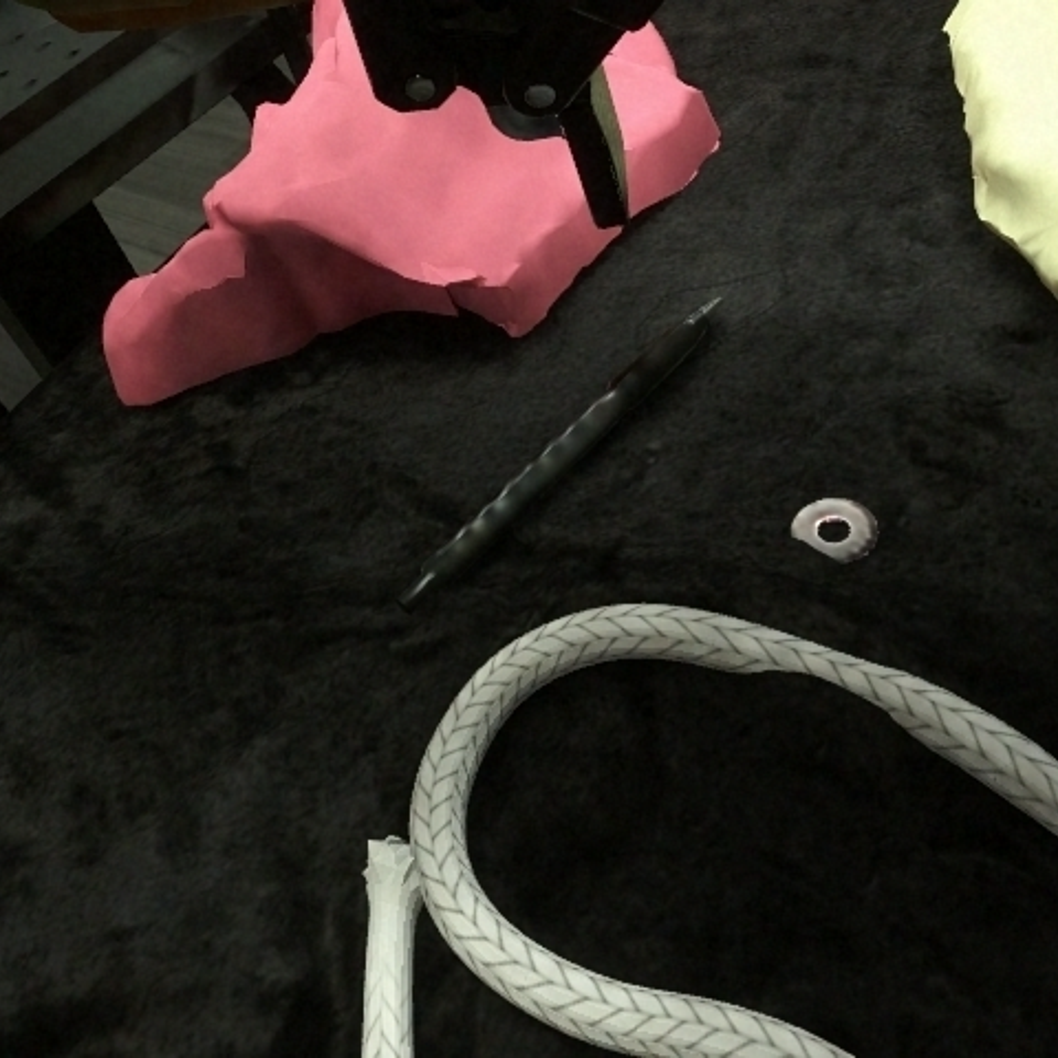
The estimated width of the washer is 2 centimeters.
